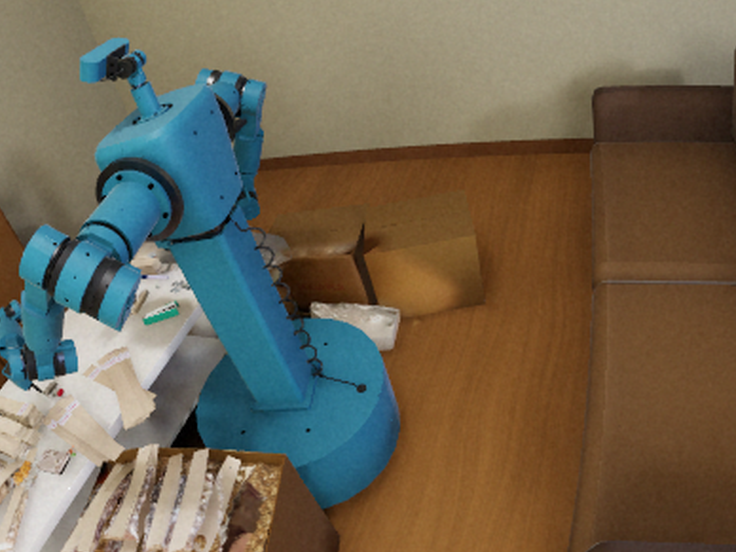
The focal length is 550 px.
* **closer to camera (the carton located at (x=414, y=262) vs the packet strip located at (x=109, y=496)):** the packet strip
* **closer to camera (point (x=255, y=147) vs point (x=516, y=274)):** point (x=255, y=147)
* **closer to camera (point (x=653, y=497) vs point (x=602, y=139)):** point (x=653, y=497)
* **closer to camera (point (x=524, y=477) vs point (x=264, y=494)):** point (x=264, y=494)
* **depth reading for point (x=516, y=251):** 2.15 m
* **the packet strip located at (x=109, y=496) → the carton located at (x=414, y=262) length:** 1.20 m
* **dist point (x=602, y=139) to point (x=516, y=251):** 0.56 m
